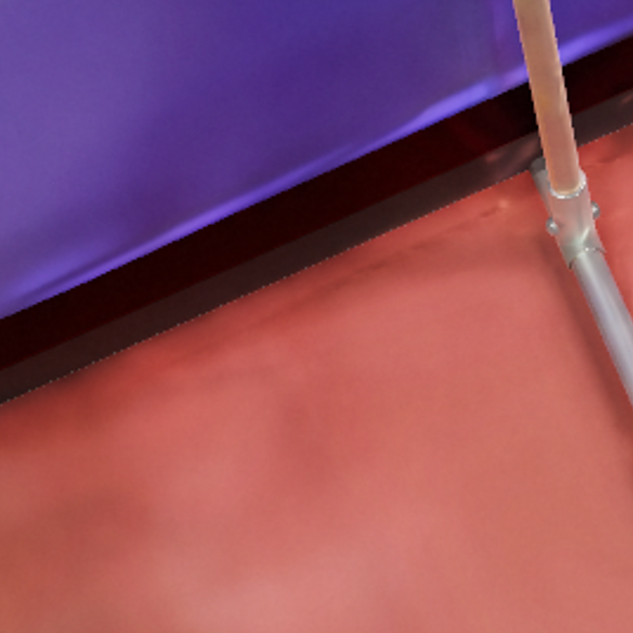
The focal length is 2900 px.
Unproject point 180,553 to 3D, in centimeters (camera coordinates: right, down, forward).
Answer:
(-8.6, 15.0, 183.1)

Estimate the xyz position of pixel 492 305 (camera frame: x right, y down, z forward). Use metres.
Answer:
(0.113, -0.007, 1.871)

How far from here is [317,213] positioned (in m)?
1.88

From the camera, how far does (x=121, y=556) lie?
1.84 metres

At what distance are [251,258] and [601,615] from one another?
0.33 m

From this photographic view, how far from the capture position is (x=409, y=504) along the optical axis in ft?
5.96

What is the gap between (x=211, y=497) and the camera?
1.84 meters

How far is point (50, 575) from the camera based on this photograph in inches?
72.50

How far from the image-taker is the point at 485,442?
1827 mm

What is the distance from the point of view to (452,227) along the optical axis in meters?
1.90

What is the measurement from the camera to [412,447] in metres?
1.83

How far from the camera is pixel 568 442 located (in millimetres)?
1816

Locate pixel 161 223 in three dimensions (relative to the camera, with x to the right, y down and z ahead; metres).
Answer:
(-0.094, -0.056, 1.752)
